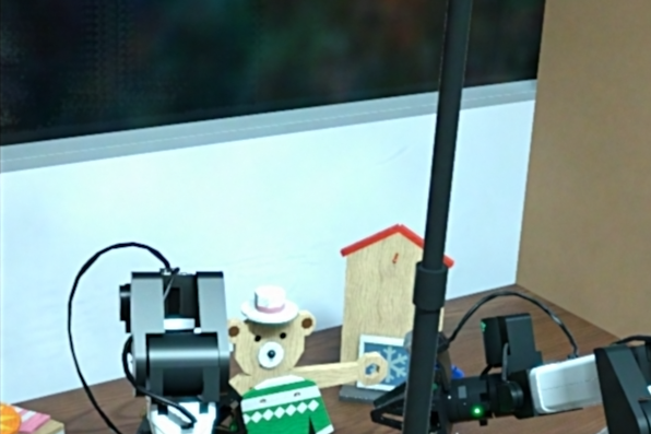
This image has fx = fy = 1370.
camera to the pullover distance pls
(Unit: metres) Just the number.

1.8

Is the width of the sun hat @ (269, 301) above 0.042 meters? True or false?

true

